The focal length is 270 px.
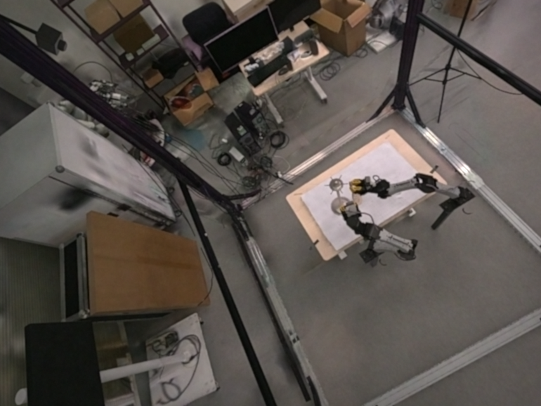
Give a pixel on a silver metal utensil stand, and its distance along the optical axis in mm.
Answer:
[333, 185], 1612 mm

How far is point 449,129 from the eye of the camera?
100.42 inches

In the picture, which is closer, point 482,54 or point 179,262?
point 482,54

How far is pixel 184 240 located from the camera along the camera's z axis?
283.6cm

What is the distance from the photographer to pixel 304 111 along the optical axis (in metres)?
3.171

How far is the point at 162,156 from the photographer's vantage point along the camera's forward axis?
191.6 centimetres

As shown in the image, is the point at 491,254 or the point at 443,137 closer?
the point at 491,254

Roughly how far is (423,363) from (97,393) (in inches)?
85.83

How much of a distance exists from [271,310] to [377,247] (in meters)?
1.276

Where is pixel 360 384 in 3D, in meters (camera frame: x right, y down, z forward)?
(0.705, 1.419, 2.084)

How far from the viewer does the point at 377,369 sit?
6.830ft

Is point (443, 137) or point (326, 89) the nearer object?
point (443, 137)

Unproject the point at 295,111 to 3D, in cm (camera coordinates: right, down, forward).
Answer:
(30.2, -109.6, 320.8)

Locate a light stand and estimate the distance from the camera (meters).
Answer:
[446, 67], 2.342 meters

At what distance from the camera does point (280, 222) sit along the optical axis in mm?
2773

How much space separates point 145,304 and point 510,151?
3302 mm

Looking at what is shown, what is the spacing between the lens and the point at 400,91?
8.386 ft

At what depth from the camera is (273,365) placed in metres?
2.331

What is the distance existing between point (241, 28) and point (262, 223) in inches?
71.26
